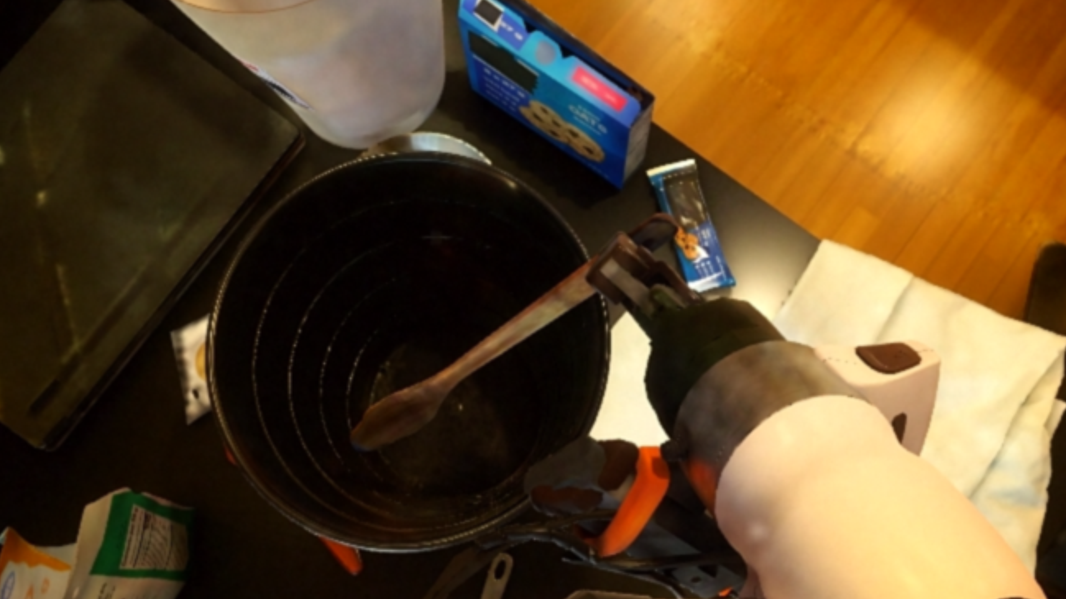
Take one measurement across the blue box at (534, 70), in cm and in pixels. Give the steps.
Physical size ≈ 21.4 cm
Opposite edges: (458, 14), (645, 152)
Size in the image = √((645 − 458)² + (152 − 14)²) = 232 px
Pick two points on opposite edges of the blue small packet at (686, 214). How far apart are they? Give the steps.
Physical size ≈ 13.3 cm
Opposite edges: (669, 164), (711, 287)
Size in the image = √((711 − 669)² + (287 − 164)²) = 130 px
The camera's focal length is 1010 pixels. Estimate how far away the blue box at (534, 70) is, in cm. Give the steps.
Distance = focal length × physical size ÷ size in the image = 1010 × 21.4 ÷ 232 = 93.2 cm
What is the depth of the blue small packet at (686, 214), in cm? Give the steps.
Distance = focal length × physical size ÷ size in the image = 1010 × 13.3 ÷ 130 = 103.3 cm
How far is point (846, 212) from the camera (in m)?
1.816
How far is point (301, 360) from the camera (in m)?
0.812
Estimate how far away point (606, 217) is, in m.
1.005
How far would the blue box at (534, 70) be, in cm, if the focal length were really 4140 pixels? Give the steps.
Distance = focal length × physical size ÷ size in the image = 4140 × 21.4 ÷ 232 = 381.9 cm
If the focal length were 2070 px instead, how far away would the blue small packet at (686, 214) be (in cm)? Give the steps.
Distance = focal length × physical size ÷ size in the image = 2070 × 13.3 ÷ 130 = 211.8 cm
